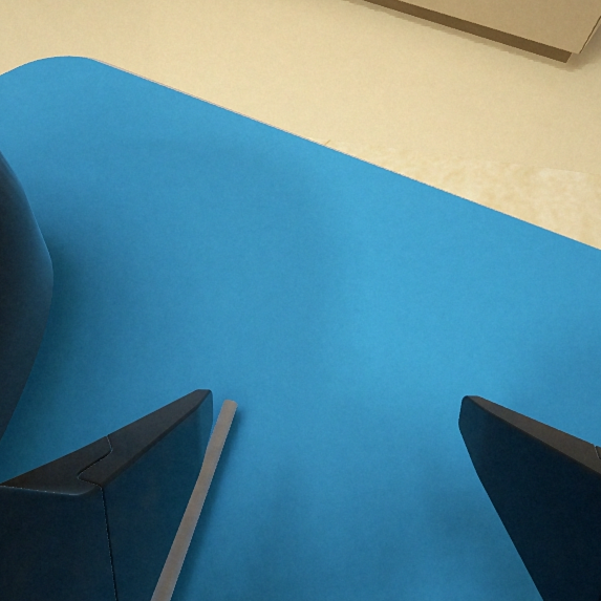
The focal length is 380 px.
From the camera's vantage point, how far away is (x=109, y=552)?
0.196 feet

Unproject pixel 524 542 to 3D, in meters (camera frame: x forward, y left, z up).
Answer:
(0.080, -0.048, -0.052)

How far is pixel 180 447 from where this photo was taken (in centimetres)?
8.4

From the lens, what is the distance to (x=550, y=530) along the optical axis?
0.073 meters

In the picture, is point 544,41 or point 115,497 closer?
point 115,497

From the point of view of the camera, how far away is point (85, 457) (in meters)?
0.065

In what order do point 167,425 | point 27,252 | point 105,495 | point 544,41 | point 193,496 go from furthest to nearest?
point 544,41 > point 27,252 > point 193,496 > point 167,425 > point 105,495

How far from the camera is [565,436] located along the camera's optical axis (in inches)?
3.10

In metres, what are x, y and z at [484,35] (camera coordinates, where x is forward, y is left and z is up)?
(1.033, -0.491, 0.706)

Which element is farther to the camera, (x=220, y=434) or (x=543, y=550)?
(x=220, y=434)

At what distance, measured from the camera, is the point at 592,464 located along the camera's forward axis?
67 mm

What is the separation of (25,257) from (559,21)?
1180mm

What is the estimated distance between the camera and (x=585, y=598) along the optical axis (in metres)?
0.065

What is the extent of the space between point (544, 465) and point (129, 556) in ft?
0.261

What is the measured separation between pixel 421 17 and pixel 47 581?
4.553 ft

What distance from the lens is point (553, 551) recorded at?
0.072 m

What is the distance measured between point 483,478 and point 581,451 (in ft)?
0.095

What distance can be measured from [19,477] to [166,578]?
9.4 centimetres

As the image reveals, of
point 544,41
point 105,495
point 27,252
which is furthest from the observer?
point 544,41

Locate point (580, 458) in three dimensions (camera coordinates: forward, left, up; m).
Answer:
(0.069, -0.052, -0.029)

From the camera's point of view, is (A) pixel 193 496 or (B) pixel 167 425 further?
(A) pixel 193 496

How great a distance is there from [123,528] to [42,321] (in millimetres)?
146

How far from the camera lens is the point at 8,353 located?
0.149m
